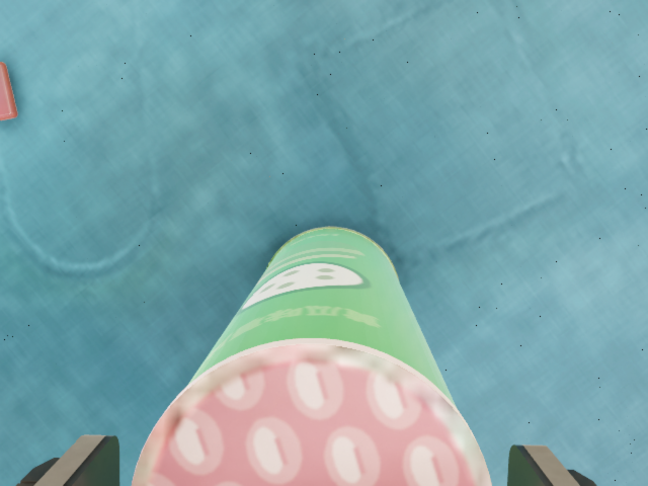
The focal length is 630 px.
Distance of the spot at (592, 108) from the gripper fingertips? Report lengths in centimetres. ~24.2 cm.
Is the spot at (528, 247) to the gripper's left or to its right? Right.
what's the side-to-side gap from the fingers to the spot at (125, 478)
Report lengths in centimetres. 10.2 cm left.
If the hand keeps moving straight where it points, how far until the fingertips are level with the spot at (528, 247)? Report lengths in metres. ~0.174 m.
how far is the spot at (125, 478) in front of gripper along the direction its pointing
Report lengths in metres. ~0.177 m.
